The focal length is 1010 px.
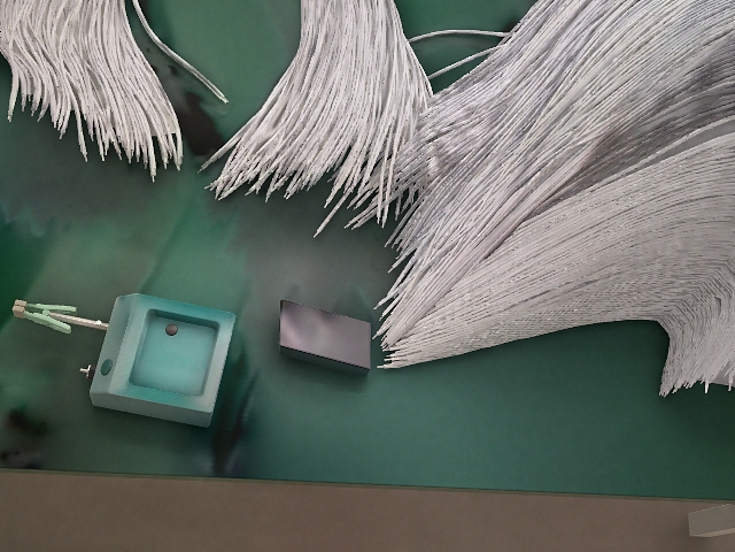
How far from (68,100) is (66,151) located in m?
0.051

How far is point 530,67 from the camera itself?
102.8cm

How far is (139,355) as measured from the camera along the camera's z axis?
908mm

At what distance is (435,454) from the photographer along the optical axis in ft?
3.232

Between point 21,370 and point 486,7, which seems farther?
point 486,7

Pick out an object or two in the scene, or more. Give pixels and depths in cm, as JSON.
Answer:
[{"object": "dark grey adapter", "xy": [295, 334], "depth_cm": 95.8}, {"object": "teal square box", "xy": [159, 342], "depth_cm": 91.5}]

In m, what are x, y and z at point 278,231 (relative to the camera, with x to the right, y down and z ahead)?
(-0.090, -0.045, 1.031)

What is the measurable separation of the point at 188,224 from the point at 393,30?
11.79 inches

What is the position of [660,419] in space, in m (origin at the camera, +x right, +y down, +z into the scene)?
(0.300, 0.146, 1.039)

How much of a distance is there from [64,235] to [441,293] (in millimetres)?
372

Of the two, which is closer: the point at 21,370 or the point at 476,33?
the point at 21,370

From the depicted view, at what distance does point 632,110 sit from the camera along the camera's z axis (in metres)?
0.911

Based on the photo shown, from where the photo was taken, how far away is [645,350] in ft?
3.481

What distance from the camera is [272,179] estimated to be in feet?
3.352

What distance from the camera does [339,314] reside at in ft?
3.327

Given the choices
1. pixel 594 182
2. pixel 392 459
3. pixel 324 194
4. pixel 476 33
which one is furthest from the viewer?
pixel 476 33

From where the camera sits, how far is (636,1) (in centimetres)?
97.1

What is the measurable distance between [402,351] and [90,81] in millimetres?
420
